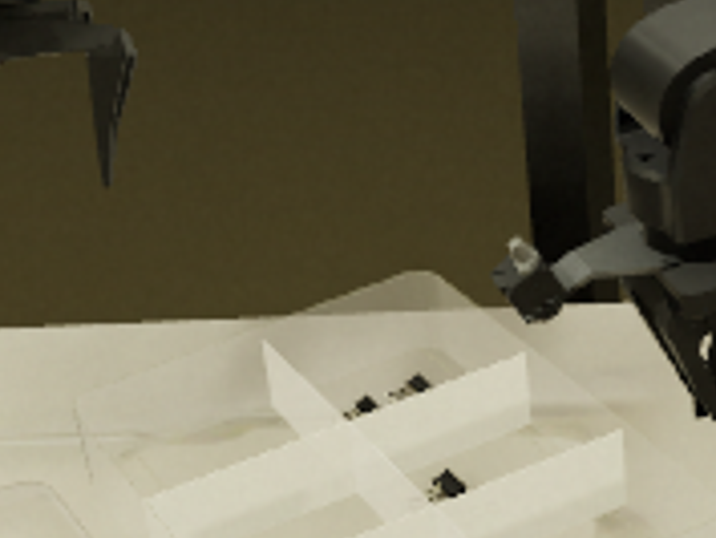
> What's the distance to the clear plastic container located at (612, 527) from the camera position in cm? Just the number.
111.7
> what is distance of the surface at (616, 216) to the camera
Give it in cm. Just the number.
106.3
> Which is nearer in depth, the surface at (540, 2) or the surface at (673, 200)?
surface at (673, 200)
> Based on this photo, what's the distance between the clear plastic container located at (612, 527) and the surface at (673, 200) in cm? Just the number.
22.0
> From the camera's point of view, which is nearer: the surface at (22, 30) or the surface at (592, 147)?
surface at (22, 30)
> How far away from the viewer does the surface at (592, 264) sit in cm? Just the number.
101.7
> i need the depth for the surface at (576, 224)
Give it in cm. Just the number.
159.0
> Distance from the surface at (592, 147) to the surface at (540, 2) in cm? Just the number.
13.1
